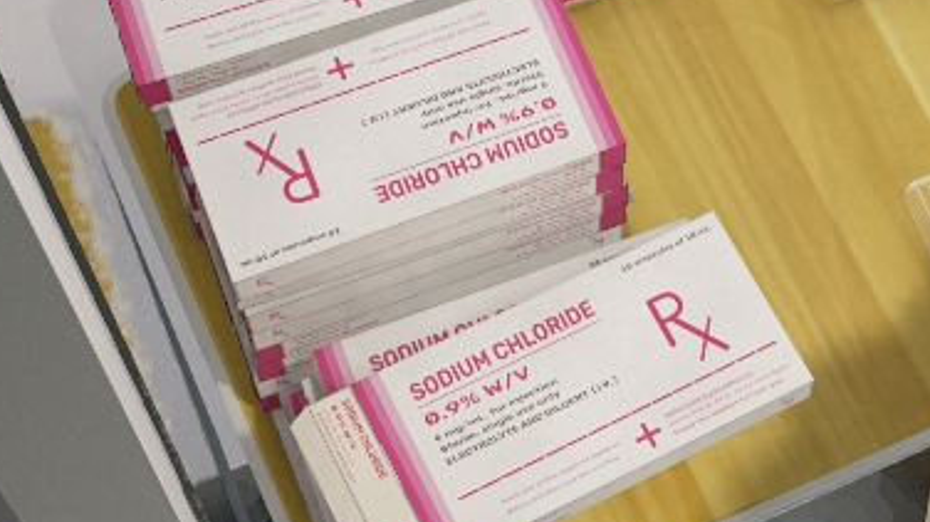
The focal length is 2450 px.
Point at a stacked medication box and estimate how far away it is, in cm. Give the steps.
Position in the image: (278, 137)
Endpoints: (203, 203), (590, 64)
Apparent size = √((590 − 203)² + (203 − 64)²) = 411 px
True size ≈ 20.8 cm
Distance from the camera = focal length × true size ÷ apparent size = 2450 × 20.8 ÷ 411 = 124.0 cm
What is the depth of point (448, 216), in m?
1.230
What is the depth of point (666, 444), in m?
1.220
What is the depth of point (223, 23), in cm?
126.3
